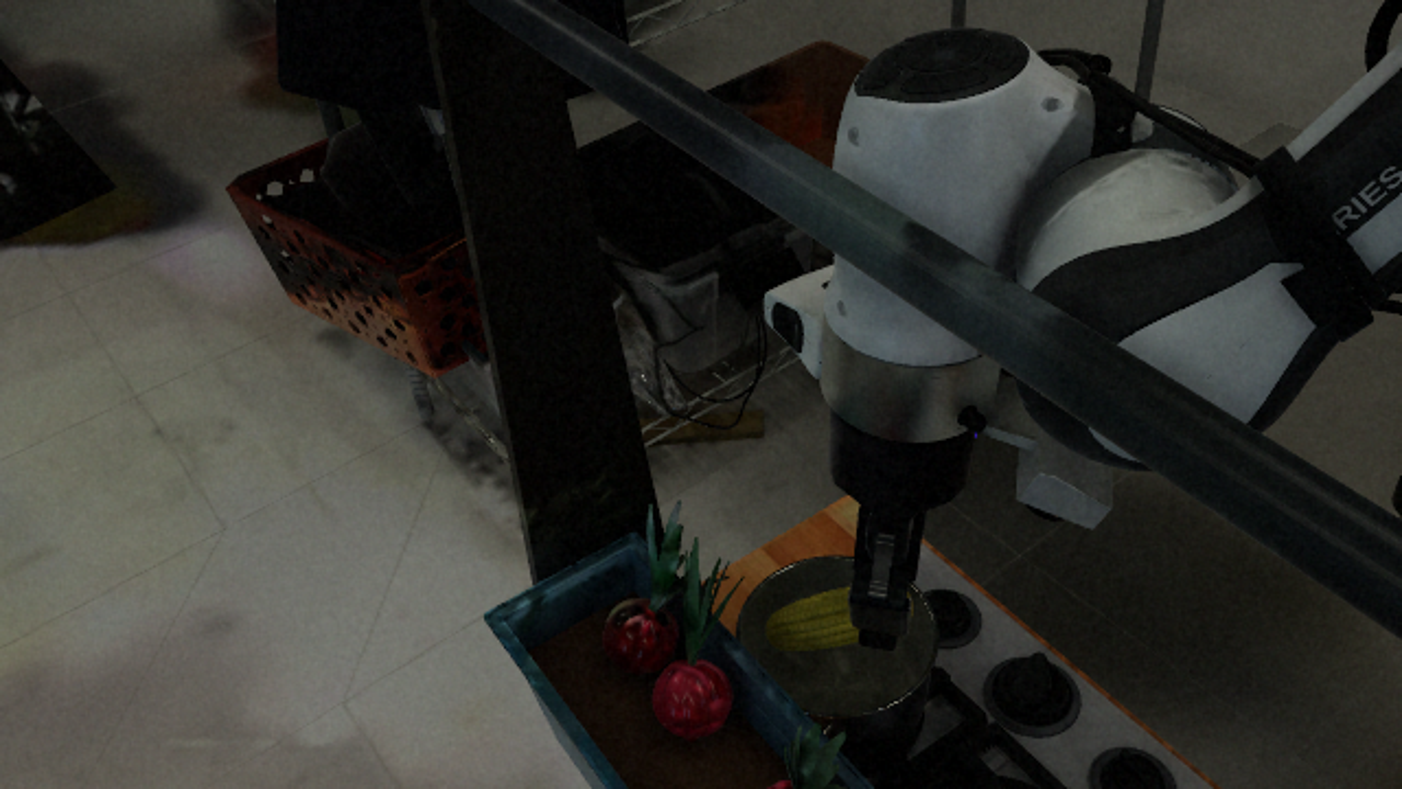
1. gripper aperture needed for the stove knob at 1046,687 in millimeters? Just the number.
45
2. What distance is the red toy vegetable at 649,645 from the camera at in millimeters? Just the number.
656
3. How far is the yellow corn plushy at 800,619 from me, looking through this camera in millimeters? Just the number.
732
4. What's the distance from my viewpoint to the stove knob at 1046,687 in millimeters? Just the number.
766
